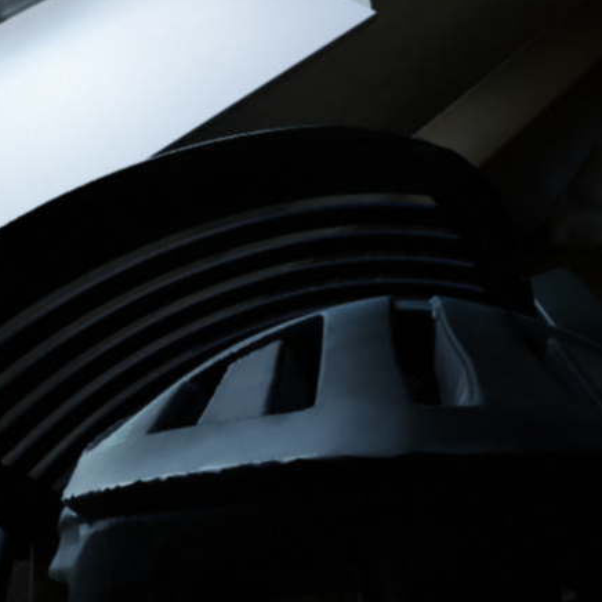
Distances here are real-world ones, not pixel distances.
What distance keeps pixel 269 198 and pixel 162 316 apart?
137 millimetres

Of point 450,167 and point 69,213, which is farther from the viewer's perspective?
point 69,213

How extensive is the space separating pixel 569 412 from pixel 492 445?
0.02 metres

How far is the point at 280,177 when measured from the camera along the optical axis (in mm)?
321

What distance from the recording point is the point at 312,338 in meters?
0.17

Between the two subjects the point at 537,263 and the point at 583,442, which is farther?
the point at 537,263

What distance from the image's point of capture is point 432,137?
1.699 ft

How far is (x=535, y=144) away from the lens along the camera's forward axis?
50.6 cm

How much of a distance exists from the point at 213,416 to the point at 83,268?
11.26 inches

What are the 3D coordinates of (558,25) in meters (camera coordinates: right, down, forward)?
(0.344, -0.372, 0.541)

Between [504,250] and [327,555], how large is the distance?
0.890 ft

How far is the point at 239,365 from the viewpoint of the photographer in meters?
0.15

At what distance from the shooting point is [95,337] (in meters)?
0.39

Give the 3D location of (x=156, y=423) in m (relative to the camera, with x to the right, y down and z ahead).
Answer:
(-0.031, 0.027, 0.117)

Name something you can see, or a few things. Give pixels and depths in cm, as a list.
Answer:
- black office chair (75,217): 33.8 cm

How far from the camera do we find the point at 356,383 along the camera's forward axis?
9.5cm

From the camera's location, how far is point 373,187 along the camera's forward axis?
30.9 centimetres

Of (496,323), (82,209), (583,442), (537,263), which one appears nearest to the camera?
(583,442)
